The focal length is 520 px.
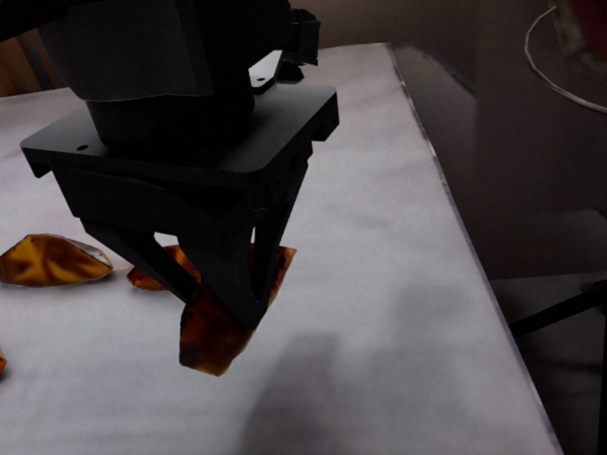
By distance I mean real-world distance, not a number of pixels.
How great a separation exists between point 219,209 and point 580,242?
971 millimetres

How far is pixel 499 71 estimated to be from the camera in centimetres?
79.0

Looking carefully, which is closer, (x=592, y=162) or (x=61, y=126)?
(x=61, y=126)

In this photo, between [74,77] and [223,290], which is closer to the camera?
[74,77]

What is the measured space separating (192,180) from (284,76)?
0.11 meters

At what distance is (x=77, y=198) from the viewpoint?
18.6cm

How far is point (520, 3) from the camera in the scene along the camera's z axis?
73.2 cm

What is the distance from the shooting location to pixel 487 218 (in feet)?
3.12

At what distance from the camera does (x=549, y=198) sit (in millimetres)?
918

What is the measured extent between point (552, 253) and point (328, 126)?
93.2 centimetres

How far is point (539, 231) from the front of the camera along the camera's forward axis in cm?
96.2

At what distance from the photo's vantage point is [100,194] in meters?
0.18

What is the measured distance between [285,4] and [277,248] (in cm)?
10.1

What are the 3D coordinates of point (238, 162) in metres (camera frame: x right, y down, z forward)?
(-0.019, -0.019, 0.151)

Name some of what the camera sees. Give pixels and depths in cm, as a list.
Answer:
- pointed amber-brown chunk (36,262): 36.4 cm

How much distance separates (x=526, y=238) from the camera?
0.97 meters

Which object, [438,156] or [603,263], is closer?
[438,156]

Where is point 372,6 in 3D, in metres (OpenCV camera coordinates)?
(0.099, -0.315, 0.743)
